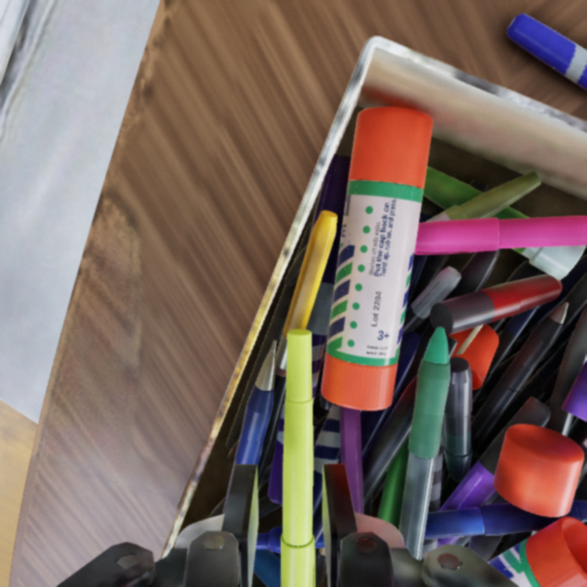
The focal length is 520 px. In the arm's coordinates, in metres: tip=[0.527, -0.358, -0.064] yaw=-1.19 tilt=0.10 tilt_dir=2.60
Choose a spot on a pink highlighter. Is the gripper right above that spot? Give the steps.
Pink highlighter: at (547, 227)
Going straight down, the gripper lands at: (293, 469)
Gap right in the picture ≈ 0.087 m
Gap up in the picture ≈ 0.081 m
Picture right, in the arm's axes = (cos(yaw), sin(yaw)) = (cos(-1.19), sin(-1.19)) = (0.372, -0.928)
Picture up, in the arm's axes = (-sin(yaw), cos(yaw)) = (0.928, 0.372)
Move = gap right · picture right + gap up · picture up = 0.087 · (0.372, -0.928) + 0.081 · (0.928, 0.372) = (0.108, -0.051) m
Target = tip + move = (0.527, -0.358) + (0.108, -0.051) = (0.635, -0.409) m
Length of the move = √(0.108² + (-0.051)²) = 0.119 m
Lined up (within 0.02 m)? 0.119 ≥ 0.02, so no
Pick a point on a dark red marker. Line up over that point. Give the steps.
Dark red marker: at (492, 300)
Going straight down, the gripper lands at: (293, 469)
Gap right in the picture ≈ 0.072 m
Gap up in the picture ≈ 0.055 m
Picture right, in the arm's axes = (cos(yaw), sin(yaw)) = (cos(-1.19), sin(-1.19)) = (0.372, -0.928)
Picture up, in the arm's axes = (-sin(yaw), cos(yaw)) = (0.928, 0.372)
Move = gap right · picture right + gap up · picture up = 0.072 · (0.372, -0.928) + 0.055 · (0.928, 0.372) = (0.078, -0.046) m
Target = tip + move = (0.527, -0.358) + (0.078, -0.046) = (0.605, -0.404) m
Length of the move = √(0.078² + (-0.046)²) = 0.091 m
Already lined up (within 0.02 m)? 0.091 ≥ 0.02, so no
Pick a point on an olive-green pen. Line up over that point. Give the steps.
Olive-green pen: at (493, 202)
Going straight down, the gripper lands at: (293, 469)
Gap right in the picture ≈ 0.073 m
Gap up in the picture ≈ 0.089 m
Picture right, in the arm's axes = (cos(yaw), sin(yaw)) = (cos(-1.19), sin(-1.19)) = (0.372, -0.928)
Picture up, in the arm's axes = (-sin(yaw), cos(yaw)) = (0.928, 0.372)
Move = gap right · picture right + gap up · picture up = 0.073 · (0.372, -0.928) + 0.089 · (0.928, 0.372) = (0.110, -0.035) m
Target = tip + move = (0.527, -0.358) + (0.110, -0.035) = (0.637, -0.393) m
Length of the move = √(0.110² + (-0.035)²) = 0.115 m
Already lined up (within 0.02 m)? 0.115 ≥ 0.02, so no
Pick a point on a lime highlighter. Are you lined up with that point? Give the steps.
Lime highlighter: at (302, 404)
Going straight down, the gripper lands at: (293, 469)
Gap right in the picture ≈ 0.003 m
Gap up in the picture ≈ 0.025 m
Picture right, in the arm's axes = (cos(yaw), sin(yaw)) = (cos(-1.19), sin(-1.19)) = (0.372, -0.928)
Picture up, in the arm's axes = (-sin(yaw), cos(yaw)) = (0.928, 0.372)
Move = gap right · picture right + gap up · picture up = 0.003 · (0.372, -0.928) + 0.025 · (0.928, 0.372) = (0.024, 0.007) m
Target = tip + move = (0.527, -0.358) + (0.024, 0.007) = (0.551, -0.351) m
Length of the move = √(0.024² + 0.007²) = 0.025 m
Lined up (within 0.02 m)? 0.025 ≥ 0.02, so no
